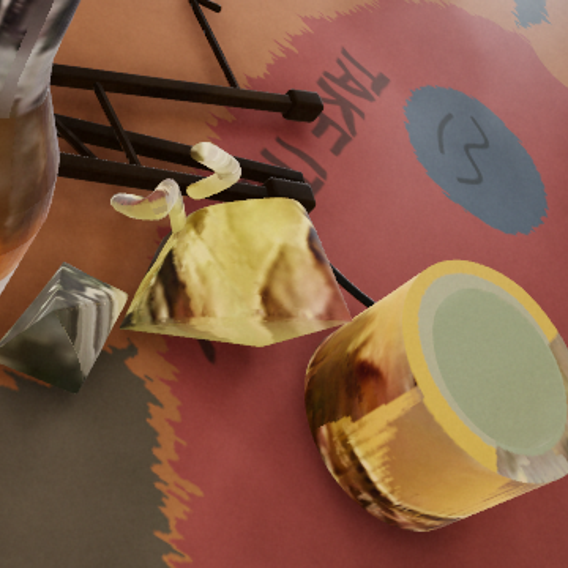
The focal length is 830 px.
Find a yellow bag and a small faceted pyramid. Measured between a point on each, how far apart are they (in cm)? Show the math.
Yellow bag: at (250, 292), depth ≈ 24.5 cm
Small faceted pyramid: at (51, 328), depth ≈ 21.3 cm
Gap in the image plane ≈ 5.3 cm
Depth gap = 24.5 − 21.3 = 3.2 cm
Total distance = √(gap in the image plane² + depth gap²) = √(5.3² + 3.2²) = 6.2 cm
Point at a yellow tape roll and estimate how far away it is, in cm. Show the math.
Pixel: (450, 382)
Edge pixels: (321, 458), (561, 338)
Span in the image = √((561 − 321)² + (458 − 338)²) = 268 px
True span ≈ 8.9 cm
Depth = focal length × true span / span in the image = 830 × 8.9 / 268 = 27.6 cm
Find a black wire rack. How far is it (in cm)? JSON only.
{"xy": [84, 163], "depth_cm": 25.5}
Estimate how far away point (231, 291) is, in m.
0.247
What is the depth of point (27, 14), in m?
0.134
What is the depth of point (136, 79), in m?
0.298
